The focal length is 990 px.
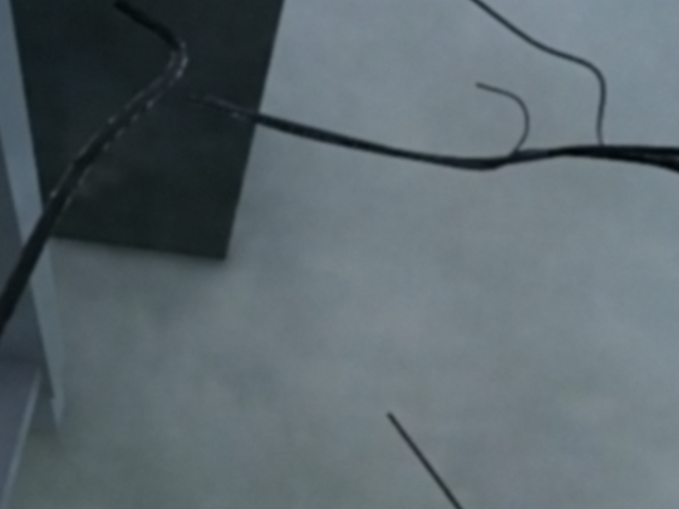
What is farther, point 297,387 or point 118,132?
point 297,387

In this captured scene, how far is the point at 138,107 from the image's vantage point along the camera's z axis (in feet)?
1.249

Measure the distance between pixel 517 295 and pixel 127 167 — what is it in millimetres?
521

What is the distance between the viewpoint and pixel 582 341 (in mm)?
1238

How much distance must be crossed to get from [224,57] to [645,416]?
714mm

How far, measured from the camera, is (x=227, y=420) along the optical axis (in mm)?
1114

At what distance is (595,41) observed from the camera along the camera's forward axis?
144.9 cm

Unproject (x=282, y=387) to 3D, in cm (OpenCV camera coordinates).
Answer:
(-6.4, 15.1, 114.1)

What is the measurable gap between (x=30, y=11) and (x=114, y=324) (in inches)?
17.37

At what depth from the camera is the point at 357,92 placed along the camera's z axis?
4.356 feet

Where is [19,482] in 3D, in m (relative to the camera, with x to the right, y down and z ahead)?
(-0.327, 0.233, 1.048)

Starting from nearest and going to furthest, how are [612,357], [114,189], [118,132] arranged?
[118,132] < [114,189] < [612,357]

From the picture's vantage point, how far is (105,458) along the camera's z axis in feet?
3.521

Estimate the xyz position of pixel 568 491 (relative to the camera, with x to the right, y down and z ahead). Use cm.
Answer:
(26.8, 27.7, 115.3)

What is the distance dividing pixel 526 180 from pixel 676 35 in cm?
39.4

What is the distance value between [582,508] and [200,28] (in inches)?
28.15

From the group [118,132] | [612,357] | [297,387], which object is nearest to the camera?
[118,132]

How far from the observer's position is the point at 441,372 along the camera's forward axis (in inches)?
46.64

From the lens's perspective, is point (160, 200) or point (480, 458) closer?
point (160, 200)

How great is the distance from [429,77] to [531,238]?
270 mm

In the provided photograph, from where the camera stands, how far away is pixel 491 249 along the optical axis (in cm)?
126.7

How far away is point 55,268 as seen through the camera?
1.149 metres

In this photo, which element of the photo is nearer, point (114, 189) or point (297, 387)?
point (114, 189)
